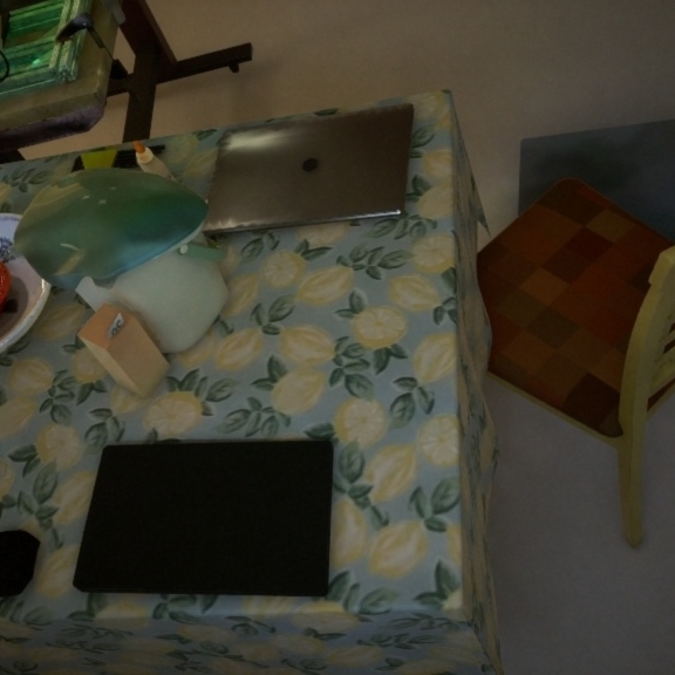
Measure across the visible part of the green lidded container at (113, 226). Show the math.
True size: about 31.5 cm
Opposite edges: (43, 189), (226, 301)
Apparent size = sqrt((226 - 43)^2 + (301 - 189)^2) = 215 px
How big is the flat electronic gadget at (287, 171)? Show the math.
True size: about 35.0 cm
Opposite edges: (209, 180), (409, 158)
Apparent size = sqrt((409 - 209)^2 + (180 - 158)^2) = 201 px
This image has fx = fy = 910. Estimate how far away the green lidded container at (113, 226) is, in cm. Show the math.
Distance = focal length * true size / apparent size = 910 * 31.5 / 215 = 133.3 cm
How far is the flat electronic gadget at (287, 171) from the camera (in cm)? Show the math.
Distance = focal length * true size / apparent size = 910 * 35.0 / 201 = 158.5 cm
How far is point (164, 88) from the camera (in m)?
3.06
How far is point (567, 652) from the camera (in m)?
1.70
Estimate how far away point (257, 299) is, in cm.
141.2
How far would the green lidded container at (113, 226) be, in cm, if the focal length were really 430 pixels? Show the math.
Distance = focal length * true size / apparent size = 430 * 31.5 / 215 = 63.0 cm
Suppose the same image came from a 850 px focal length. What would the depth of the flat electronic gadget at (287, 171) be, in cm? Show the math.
Distance = focal length * true size / apparent size = 850 * 35.0 / 201 = 148.0 cm
